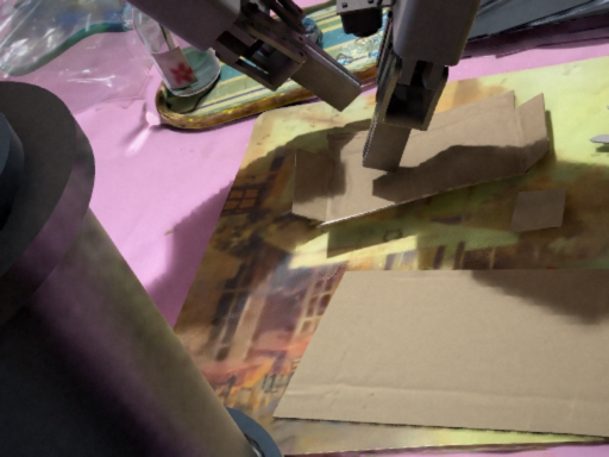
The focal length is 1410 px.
What distance separates point x=388, y=60 from the camera, in centimeters?
87.2 cm

quick q: point x=220, y=94 under 200 cm from the cam? Reply YES or NO.
YES

If you stretched a string from the flat brown cardboard sheet at x=460, y=356 straight to the brown cardboard box at x=482, y=142, how long would it be, in centimeters?
18.3 cm

Point x=60, y=250 closer than the flat brown cardboard sheet at x=460, y=356? Reply YES or NO.
YES

How much distance separates the camera from the brown cardboard box at x=482, y=142, in centimeters?
93.2 cm

Give the depth of the small brown cardboard scrap at x=538, y=211 relative to the camera. Use centimeters.
86.7 cm

Depth to point x=17, y=135, please. Use centimeters.
52.6 cm

How far does point x=520, y=151 lie from the point of view of this shot, in centimeters?
91.3 cm

